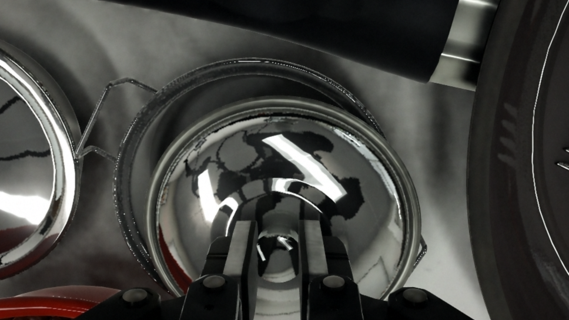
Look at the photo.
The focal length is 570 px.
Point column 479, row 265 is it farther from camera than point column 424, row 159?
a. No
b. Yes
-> a
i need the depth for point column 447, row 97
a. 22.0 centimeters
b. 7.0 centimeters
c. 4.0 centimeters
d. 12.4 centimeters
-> a
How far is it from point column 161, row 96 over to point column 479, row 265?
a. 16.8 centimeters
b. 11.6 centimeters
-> b
